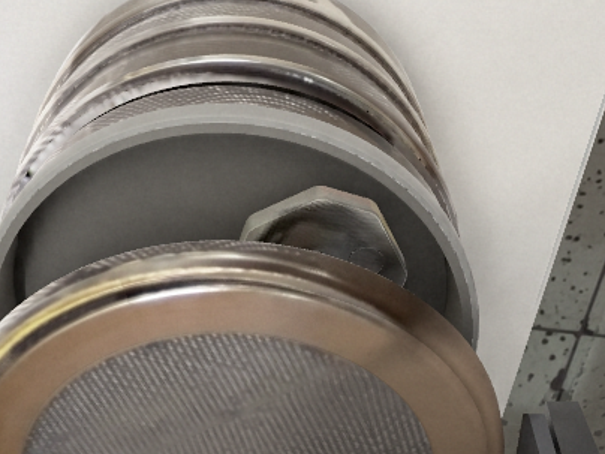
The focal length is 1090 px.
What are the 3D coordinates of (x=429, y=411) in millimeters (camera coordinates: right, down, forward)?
(15, 22, 130)

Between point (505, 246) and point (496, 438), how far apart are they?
0.249 ft

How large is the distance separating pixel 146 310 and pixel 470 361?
39 mm

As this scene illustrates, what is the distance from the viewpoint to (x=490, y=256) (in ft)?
0.68

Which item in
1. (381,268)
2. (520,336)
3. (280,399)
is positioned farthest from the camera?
(520,336)

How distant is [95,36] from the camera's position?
0.17 meters

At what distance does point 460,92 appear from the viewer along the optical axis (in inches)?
7.48

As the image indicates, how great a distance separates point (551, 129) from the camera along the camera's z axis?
19.4 cm

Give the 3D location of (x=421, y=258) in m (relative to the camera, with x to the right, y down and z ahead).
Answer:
(0.017, 0.005, 0.156)

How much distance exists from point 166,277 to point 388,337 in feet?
0.09

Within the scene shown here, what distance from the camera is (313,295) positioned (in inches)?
4.70

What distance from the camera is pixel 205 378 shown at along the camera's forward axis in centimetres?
12.6

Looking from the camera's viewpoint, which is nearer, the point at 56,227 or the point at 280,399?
the point at 280,399

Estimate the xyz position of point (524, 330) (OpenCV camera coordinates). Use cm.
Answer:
(4.4, 2.0, 21.5)

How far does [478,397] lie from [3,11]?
0.10m

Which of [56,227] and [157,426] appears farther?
[56,227]

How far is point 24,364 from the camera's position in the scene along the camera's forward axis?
0.405ft

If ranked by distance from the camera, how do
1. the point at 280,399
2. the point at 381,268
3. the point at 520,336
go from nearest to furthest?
the point at 280,399 → the point at 381,268 → the point at 520,336

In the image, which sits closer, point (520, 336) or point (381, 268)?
point (381, 268)

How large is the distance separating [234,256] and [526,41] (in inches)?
3.47

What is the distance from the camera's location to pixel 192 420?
13.0 cm

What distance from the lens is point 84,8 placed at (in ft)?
0.59
